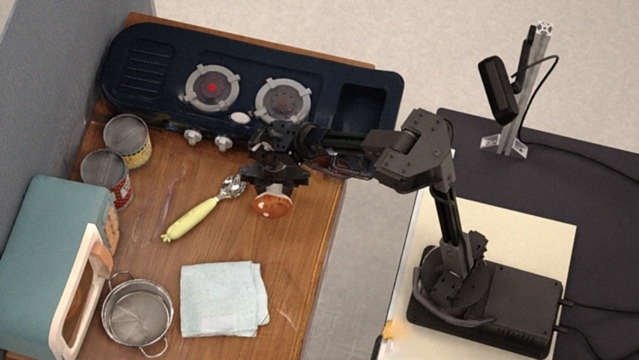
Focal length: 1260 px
How far does the camera sit from the silver metal pot seen at (125, 314)?
a) 1.03m
b) 1.80m
b
how far away is the light blue napkin seen at (241, 312) from the camera in this shot
a) 1.80m
b) 0.89m
a
I need to know: is the surface at (367, 254) over 4.5m from the camera?
a) Yes
b) No
b
what depth is the spoon seen at (196, 215) at
a) 1.29m
b) 0.90m
c) 1.86m
c
whether the surface at (219, 13) is farther from the viewer than the surface at (311, 145)
a) Yes
b) No
a
Measure the light blue napkin seen at (241, 312) to the silver metal pot seen at (125, 314), straight line.
a) 0.35m
b) 0.17m
b
Guess how far the surface at (628, 147) is from the lens.
a) 20.95m
b) 2.70m
c) 10.59m
d) 5.35m
b
